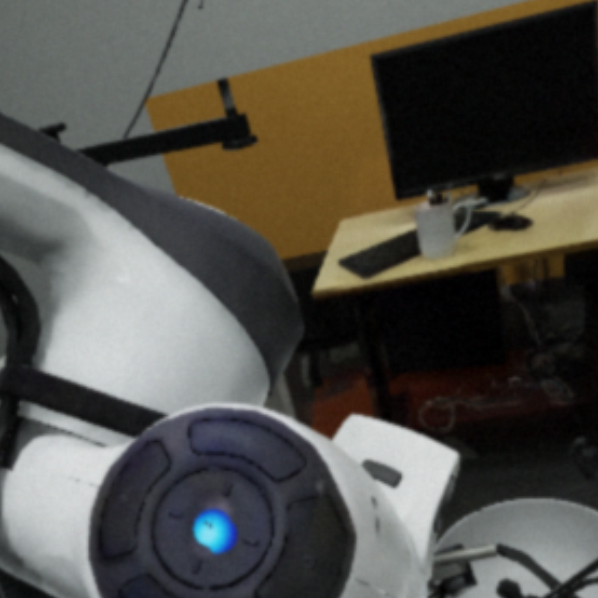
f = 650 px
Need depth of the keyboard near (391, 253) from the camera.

168.3 cm.

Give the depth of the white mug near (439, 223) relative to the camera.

The camera is 156.2 cm from the white mug near (439, 223).

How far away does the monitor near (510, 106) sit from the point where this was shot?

About 193.1 cm.

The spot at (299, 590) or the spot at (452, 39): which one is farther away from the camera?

Probably the spot at (452, 39).

